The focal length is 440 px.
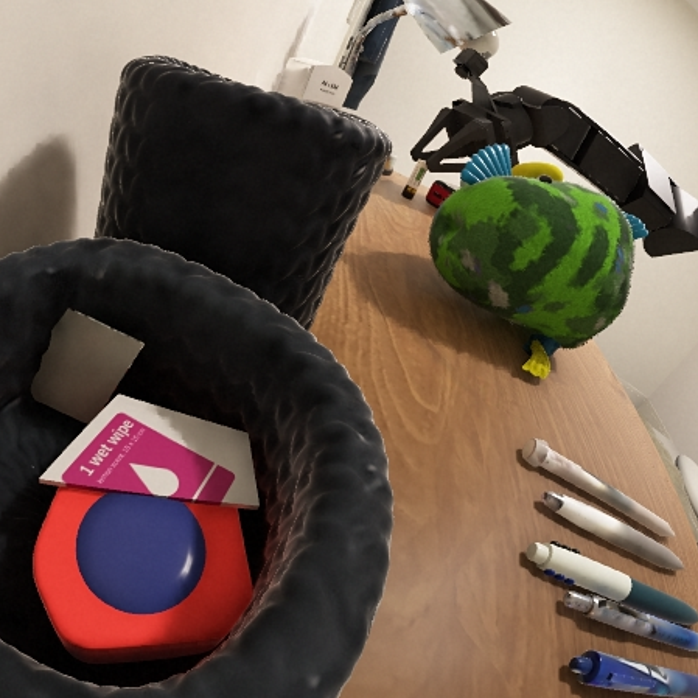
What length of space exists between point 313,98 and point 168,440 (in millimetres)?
371

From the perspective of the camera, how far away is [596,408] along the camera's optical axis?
28.4cm

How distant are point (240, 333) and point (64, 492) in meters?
0.046

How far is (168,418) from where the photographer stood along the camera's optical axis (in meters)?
0.085

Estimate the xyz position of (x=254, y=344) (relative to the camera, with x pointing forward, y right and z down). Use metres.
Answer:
(0.085, -0.018, -0.001)

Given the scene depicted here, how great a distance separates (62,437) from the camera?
0.087m

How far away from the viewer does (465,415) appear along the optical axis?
190mm

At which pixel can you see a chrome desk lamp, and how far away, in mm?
[459,14], 422 mm

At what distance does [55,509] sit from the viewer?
0.060 m

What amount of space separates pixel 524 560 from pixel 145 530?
5.20 inches

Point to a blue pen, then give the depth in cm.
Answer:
(610, 670), 10.2 cm

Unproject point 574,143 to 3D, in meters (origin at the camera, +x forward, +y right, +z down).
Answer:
(0.490, 0.299, -0.275)

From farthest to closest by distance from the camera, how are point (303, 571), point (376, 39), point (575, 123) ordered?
point (376, 39), point (575, 123), point (303, 571)

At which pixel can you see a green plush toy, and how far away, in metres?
(520, 272), 0.233 metres

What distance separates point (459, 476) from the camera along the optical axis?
0.514ft

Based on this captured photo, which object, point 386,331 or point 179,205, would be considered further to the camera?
point 386,331

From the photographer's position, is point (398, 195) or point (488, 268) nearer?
point (488, 268)

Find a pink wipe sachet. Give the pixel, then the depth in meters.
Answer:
[198, 468], 0.079 meters

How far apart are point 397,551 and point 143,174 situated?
0.406ft

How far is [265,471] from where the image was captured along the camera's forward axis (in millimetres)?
95

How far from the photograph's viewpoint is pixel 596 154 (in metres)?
0.497
